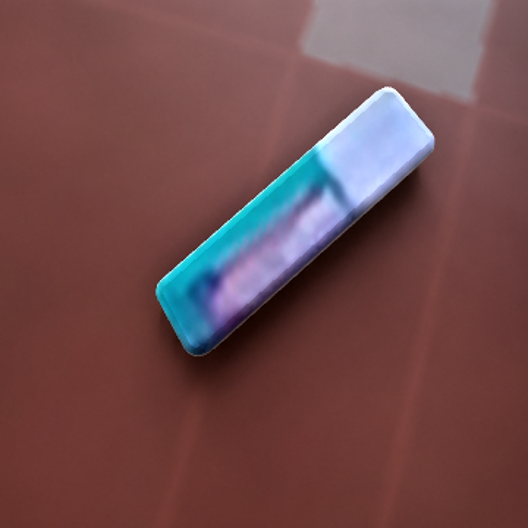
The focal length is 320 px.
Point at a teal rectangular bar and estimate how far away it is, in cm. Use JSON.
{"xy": [203, 321], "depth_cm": 9.3}
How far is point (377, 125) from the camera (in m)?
0.101
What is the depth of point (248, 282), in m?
0.094
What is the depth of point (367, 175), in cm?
9.9
